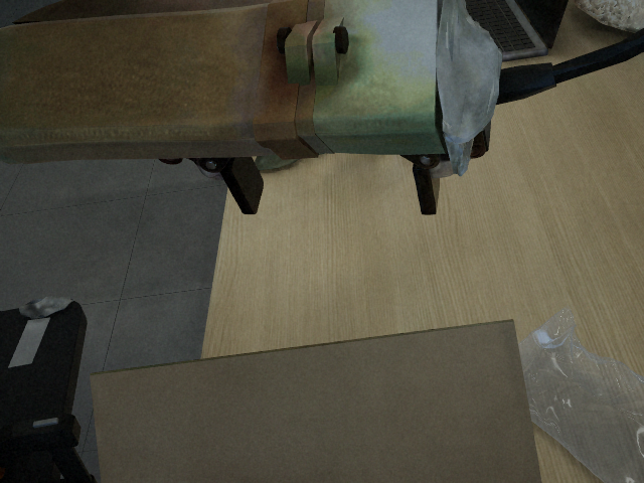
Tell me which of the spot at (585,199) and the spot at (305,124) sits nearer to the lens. The spot at (305,124).
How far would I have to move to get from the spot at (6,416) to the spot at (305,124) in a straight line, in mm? About 538 mm.
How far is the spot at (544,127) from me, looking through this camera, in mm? About 1084 mm.
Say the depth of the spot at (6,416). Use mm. About 628 mm.
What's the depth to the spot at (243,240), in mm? About 974 mm.
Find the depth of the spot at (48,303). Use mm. About 725 mm.
